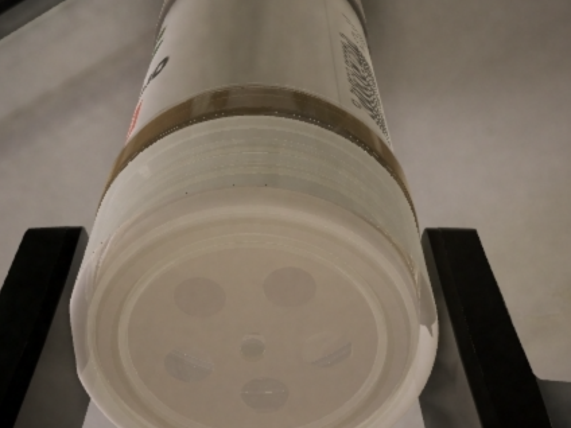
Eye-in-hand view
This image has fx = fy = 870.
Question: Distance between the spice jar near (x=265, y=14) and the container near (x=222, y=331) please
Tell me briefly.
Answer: Close to 5.9 cm.

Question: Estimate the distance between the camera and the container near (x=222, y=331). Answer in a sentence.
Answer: It's about 10.0 cm away.

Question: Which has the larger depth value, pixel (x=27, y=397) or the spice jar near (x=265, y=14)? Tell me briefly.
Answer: The spice jar near (x=265, y=14).

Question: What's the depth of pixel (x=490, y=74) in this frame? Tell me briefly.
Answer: 20.2 cm, roughly.

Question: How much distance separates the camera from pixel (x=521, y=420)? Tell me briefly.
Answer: Close to 8.0 cm.

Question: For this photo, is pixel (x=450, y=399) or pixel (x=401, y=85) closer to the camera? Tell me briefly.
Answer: Pixel (x=450, y=399), by the look of it.

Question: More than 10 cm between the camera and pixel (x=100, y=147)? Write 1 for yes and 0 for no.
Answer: 1

